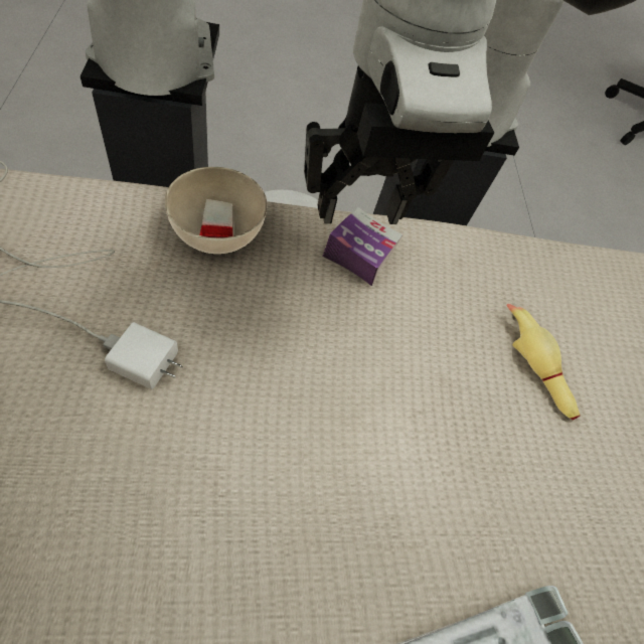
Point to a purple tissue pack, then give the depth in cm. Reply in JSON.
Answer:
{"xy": [349, 250], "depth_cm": 57.6}

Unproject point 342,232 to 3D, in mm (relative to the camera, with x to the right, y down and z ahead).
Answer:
(24, -106, 583)

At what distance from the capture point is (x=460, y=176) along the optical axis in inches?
32.52

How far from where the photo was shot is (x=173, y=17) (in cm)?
65.5

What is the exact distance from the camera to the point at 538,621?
16.47 inches

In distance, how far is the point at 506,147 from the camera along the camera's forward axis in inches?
30.98

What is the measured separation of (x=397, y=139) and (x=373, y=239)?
0.828 ft

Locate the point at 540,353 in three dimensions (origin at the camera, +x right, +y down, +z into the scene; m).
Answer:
(0.246, 0.036, 0.552)

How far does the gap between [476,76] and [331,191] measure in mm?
170

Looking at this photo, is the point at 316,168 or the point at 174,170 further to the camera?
the point at 174,170

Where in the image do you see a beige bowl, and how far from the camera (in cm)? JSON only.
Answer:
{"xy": [203, 180], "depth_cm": 59.6}

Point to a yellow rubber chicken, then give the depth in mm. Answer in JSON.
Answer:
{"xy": [539, 361], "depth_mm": 553}

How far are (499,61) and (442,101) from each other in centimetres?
45.6

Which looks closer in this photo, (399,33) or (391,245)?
(399,33)

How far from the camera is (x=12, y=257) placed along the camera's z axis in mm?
528

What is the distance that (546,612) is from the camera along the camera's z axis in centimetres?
42.1

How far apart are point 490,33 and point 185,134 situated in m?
0.460

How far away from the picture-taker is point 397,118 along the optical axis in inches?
12.46

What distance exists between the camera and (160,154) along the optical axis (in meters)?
0.798

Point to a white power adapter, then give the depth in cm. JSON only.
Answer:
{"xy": [131, 352], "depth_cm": 47.5}
